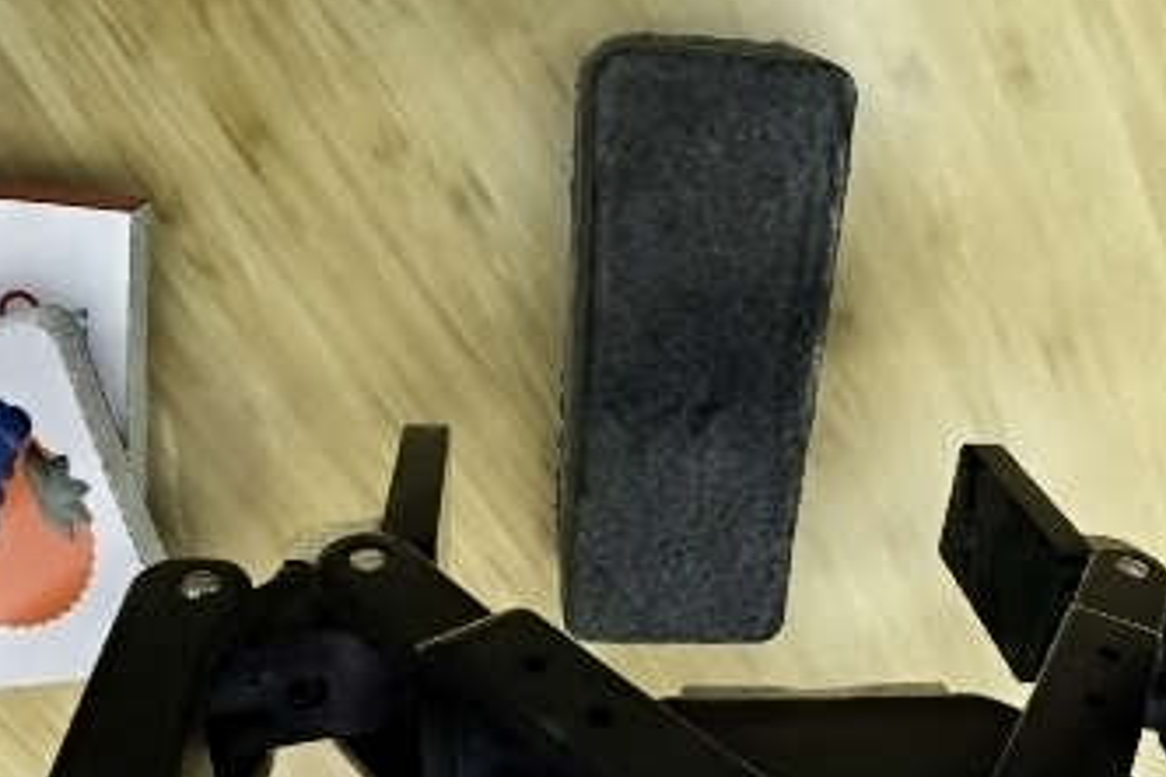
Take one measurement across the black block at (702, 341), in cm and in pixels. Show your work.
Real size: about 5.0 cm
Edge pixels: (567, 335), (822, 348)
Size in pixels = sqrt((822 - 567)^2 + (348 - 335)^2) = 255 px
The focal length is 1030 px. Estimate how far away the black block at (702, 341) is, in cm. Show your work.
Distance = focal length * real size / size in pixels = 1030 * 5.0 / 255 = 20.2 cm
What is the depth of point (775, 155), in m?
0.174
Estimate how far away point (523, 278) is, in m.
0.216
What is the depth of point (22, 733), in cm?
27.8
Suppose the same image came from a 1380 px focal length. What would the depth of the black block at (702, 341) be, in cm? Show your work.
Distance = focal length * real size / size in pixels = 1380 * 5.0 / 255 = 27.1 cm
